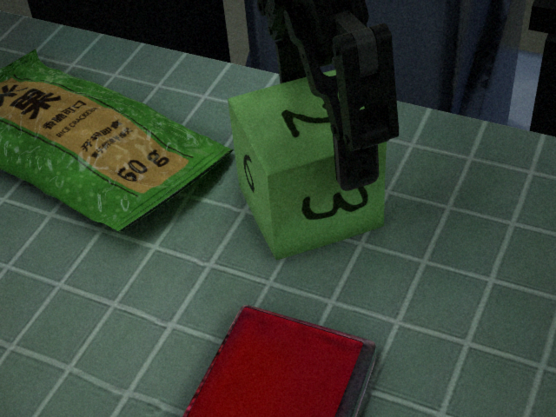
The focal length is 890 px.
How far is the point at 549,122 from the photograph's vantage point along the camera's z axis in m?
0.715

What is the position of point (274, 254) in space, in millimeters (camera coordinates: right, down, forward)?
(-2, 28, 528)

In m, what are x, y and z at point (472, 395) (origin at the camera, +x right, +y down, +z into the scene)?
(0.099, 0.096, 0.455)

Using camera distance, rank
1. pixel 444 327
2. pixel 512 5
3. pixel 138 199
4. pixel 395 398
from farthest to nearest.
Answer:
pixel 512 5
pixel 138 199
pixel 444 327
pixel 395 398

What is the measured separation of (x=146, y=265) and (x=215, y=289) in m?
0.047

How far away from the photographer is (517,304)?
493 millimetres

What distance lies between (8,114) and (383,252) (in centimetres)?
27.2

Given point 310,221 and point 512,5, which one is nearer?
point 310,221

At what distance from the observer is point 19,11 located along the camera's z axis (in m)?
2.097

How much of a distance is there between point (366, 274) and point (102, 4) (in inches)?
17.87

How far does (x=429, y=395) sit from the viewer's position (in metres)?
0.456

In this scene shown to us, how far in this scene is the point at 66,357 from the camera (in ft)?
1.603

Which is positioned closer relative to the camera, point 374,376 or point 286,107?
point 374,376

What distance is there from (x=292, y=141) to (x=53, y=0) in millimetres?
466

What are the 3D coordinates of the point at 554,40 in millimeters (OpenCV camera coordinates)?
(207, -126, 665)

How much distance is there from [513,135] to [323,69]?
28.0 cm

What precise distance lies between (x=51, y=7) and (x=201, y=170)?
393mm

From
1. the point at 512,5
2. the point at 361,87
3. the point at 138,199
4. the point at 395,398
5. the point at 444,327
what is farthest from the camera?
the point at 512,5

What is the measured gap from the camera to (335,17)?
0.416 meters

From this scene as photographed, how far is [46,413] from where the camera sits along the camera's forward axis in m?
0.464

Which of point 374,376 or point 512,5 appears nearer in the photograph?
point 374,376

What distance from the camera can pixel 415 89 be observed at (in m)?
0.802

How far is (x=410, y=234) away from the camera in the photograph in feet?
1.755
